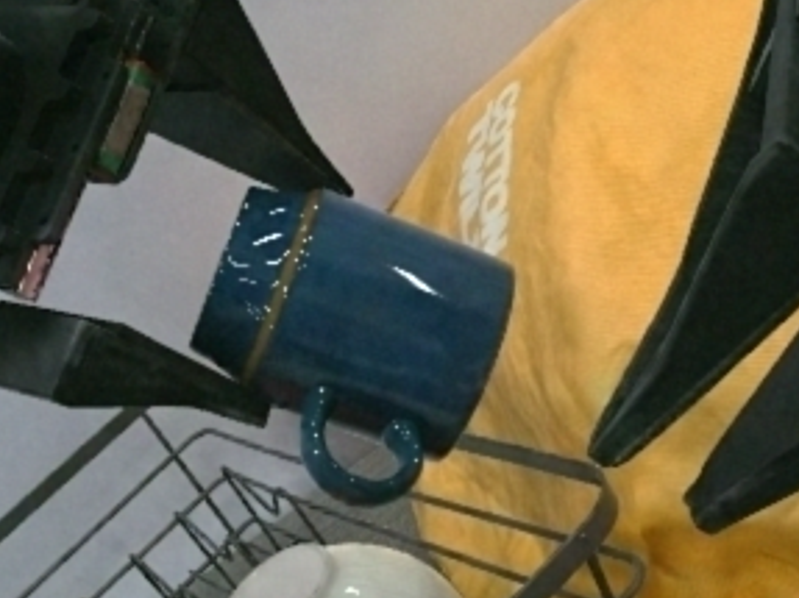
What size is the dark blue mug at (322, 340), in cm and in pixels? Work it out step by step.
Physical size: about 8.1 cm
Edges: (206, 294), (478, 403)
Size in the image = sqrt((478 - 206)^2 + (403 - 294)^2) = 293 px
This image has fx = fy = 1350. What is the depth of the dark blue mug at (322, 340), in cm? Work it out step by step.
Distance from the camera = focal length * physical size / size in the image = 1350 * 8.1 / 293 = 37.3 cm
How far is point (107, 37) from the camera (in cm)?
34.0
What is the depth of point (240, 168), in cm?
40.7
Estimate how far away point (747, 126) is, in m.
0.284
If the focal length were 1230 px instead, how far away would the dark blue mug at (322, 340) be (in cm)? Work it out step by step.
Distance from the camera = focal length * physical size / size in the image = 1230 * 8.1 / 293 = 34.0 cm
